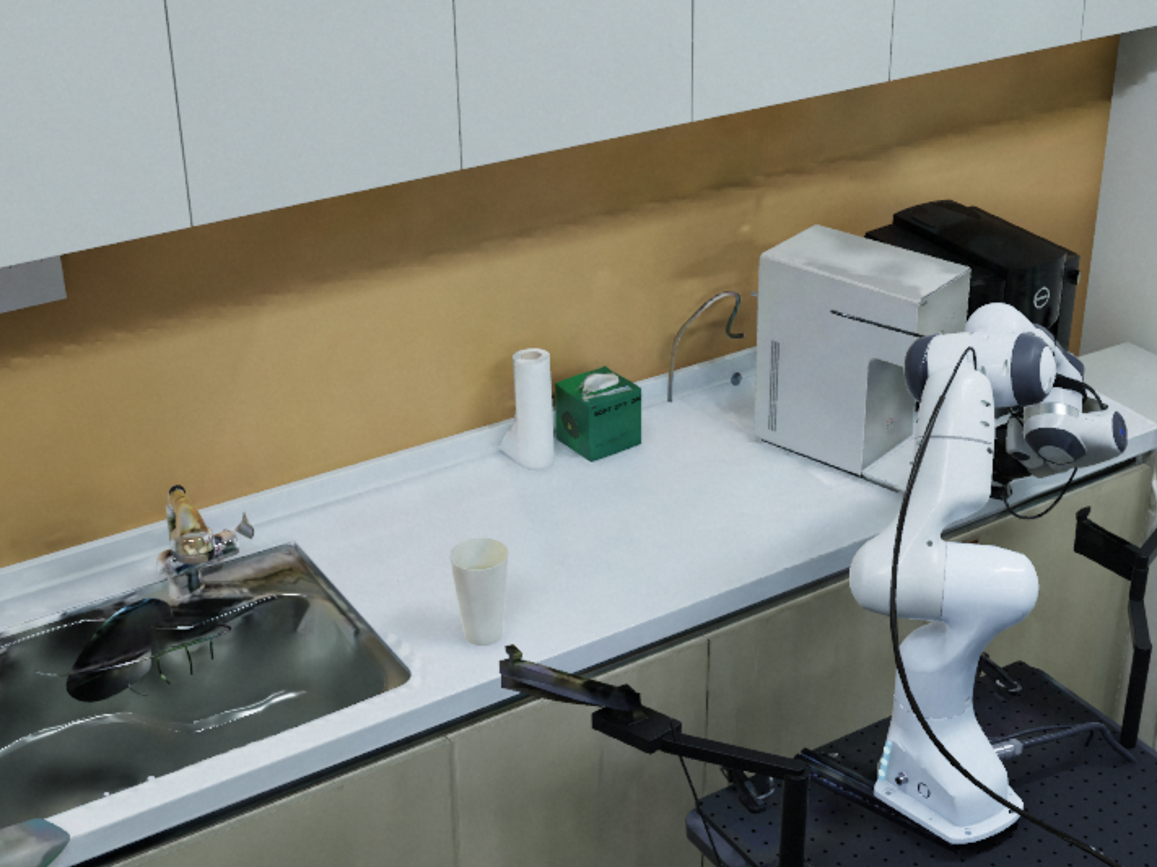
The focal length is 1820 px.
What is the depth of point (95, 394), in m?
2.814
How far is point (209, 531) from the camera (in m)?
2.604
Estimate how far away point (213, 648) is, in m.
2.849
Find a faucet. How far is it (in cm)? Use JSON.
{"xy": [186, 578], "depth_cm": 286.1}
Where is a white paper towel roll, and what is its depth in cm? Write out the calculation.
Location: (531, 448)
Edge pixels: (523, 349), (527, 469)
Apparent size = sqrt((527 - 523)^2 + (469 - 349)^2) = 120 px
Physical size: about 22.0 cm
Depth = focal length * physical size / apparent size = 1820 * 22.0 / 120 = 333.7 cm
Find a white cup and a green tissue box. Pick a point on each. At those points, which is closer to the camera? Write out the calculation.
White cup: pixel (482, 620), depth: about 272.9 cm
Green tissue box: pixel (619, 407), depth: about 326.1 cm
Compare the depths: 272.9 < 326.1
Closer: white cup
